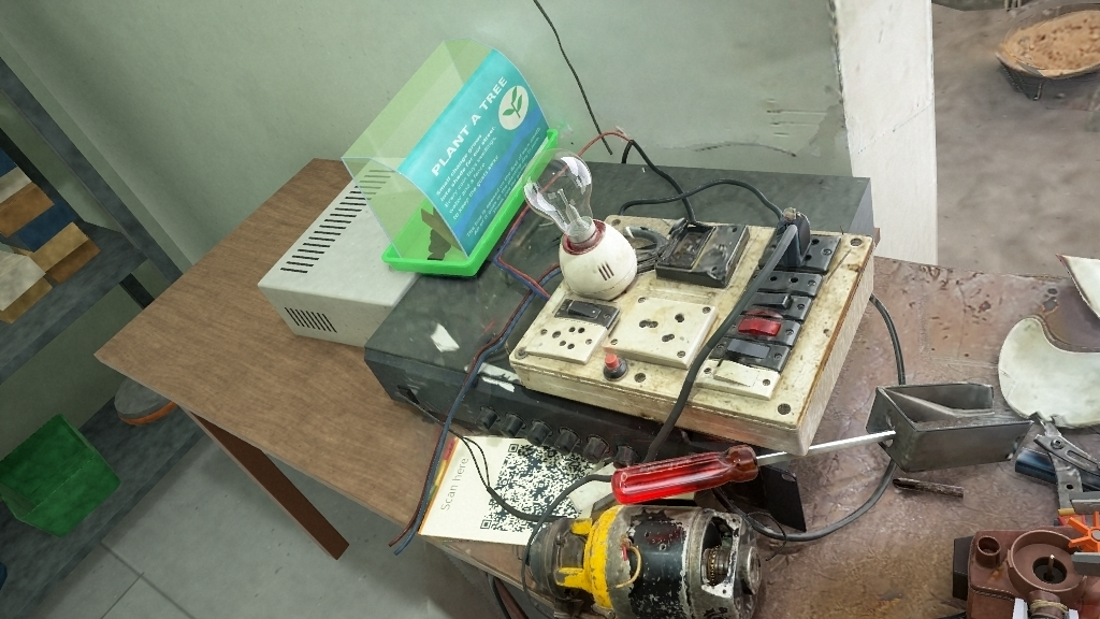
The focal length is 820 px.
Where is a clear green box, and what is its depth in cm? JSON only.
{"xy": [459, 164], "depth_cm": 89.7}
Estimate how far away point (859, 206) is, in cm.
79.5
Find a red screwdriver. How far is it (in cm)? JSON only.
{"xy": [693, 474], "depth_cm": 59.7}
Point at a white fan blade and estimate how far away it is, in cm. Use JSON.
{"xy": [1051, 384], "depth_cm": 68.7}
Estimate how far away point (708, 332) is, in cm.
66.6
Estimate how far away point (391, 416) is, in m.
0.939
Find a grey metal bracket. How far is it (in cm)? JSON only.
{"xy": [931, 447], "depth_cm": 62.7}
